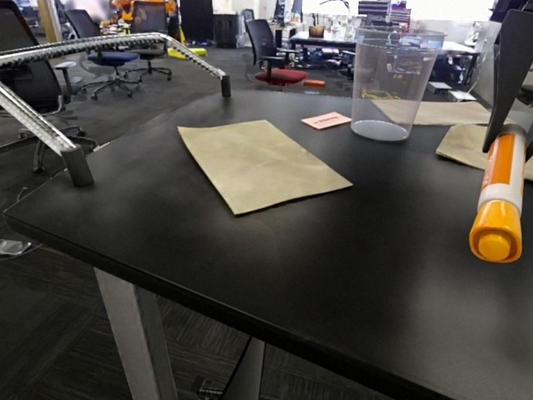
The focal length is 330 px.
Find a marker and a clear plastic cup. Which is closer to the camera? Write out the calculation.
Marker: at (508, 155), depth ≈ 17.3 cm
Clear plastic cup: at (382, 75), depth ≈ 32.5 cm
Comparison: 17.3 < 32.5
Closer to the camera: marker
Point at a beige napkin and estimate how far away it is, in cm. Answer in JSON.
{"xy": [268, 168], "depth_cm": 29.0}
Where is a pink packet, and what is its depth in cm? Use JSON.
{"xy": [324, 118], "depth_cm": 41.5}
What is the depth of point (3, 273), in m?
1.442
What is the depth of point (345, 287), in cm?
17.6
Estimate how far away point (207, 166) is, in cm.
28.5
